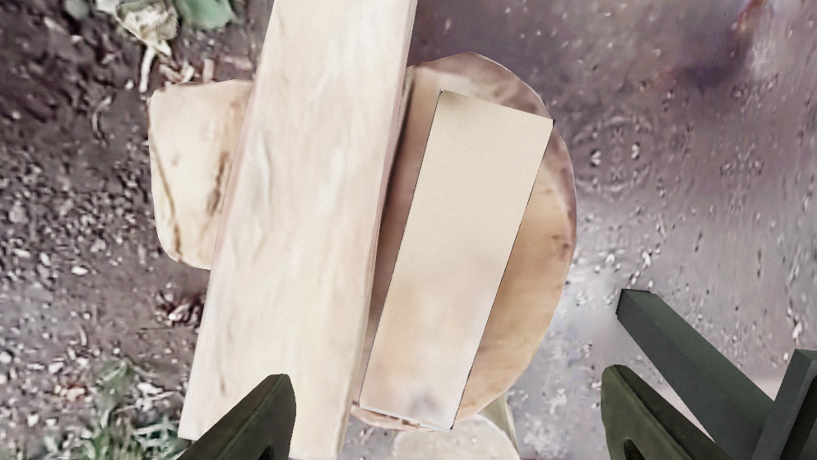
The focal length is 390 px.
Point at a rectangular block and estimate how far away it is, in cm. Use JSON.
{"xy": [415, 347], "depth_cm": 19.9}
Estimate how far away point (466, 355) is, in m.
0.200
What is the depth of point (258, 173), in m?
0.185
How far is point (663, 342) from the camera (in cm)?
41.6
